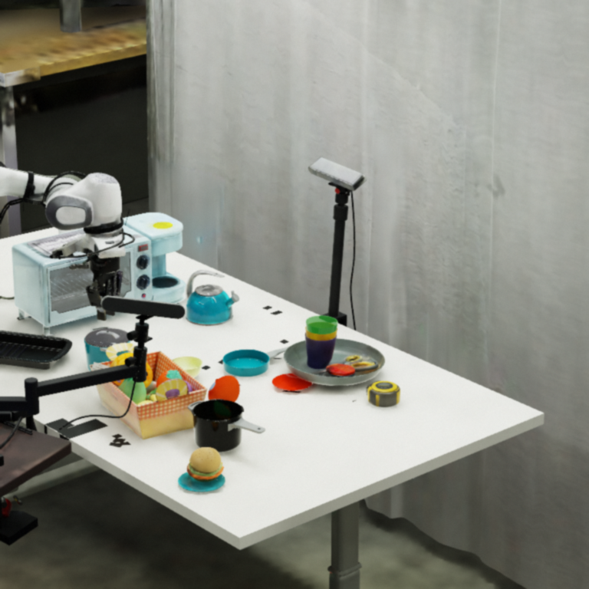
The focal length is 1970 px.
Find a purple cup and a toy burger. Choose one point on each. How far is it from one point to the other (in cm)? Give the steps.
Purple cup: pixel (324, 356), depth: about 476.6 cm
Toy burger: pixel (206, 468), depth: about 423.0 cm
Offset in the image plane: about 34.5 cm
Depth offset = 476.6 - 423.0 = 53.6 cm
Straight-line distance = sqrt(offset in the image plane^2 + depth offset^2) = sqrt(34.5^2 + 53.6^2) = 63.7 cm
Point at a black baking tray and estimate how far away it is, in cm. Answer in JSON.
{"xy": [39, 351], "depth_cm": 491.3}
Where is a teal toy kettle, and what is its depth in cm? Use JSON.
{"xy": [201, 310], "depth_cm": 506.0}
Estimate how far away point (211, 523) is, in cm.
410.2
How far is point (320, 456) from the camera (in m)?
4.377
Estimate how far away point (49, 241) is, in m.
5.064
